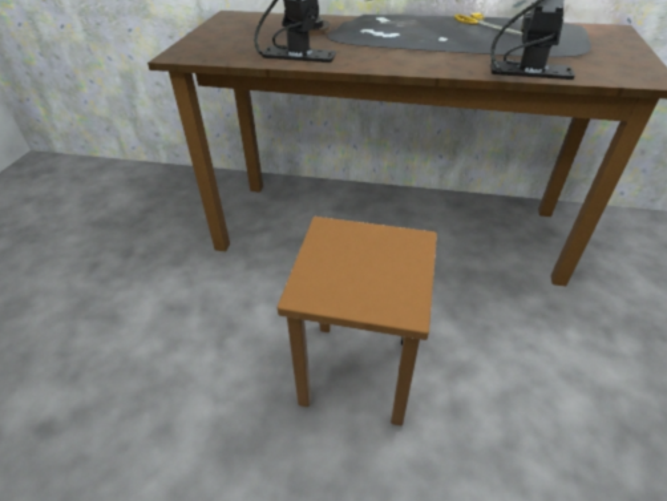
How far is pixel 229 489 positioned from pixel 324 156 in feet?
4.52

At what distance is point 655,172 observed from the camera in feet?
5.86

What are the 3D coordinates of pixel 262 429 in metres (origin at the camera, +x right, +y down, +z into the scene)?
(-0.191, 0.483, 1.214)

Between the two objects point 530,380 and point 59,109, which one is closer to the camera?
point 530,380

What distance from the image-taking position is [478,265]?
5.464ft

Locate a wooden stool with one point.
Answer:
(372, 266)

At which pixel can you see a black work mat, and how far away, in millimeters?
[451,29], 1405 millimeters

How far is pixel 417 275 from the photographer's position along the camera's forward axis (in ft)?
3.35

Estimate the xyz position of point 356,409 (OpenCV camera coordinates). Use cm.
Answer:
(6.5, 44.3, 125.2)

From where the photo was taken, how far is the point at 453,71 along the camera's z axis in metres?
1.17

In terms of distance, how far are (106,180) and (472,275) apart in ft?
5.53

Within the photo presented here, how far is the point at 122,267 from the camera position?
1.68 meters

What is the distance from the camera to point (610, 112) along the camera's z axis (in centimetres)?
116.5

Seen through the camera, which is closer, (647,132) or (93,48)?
(647,132)

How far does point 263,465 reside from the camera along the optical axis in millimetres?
1145

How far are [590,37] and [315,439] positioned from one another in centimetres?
141.0

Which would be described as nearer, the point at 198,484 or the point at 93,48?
the point at 198,484

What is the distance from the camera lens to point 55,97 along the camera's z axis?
6.792 feet

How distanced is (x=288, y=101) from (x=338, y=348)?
1055 millimetres
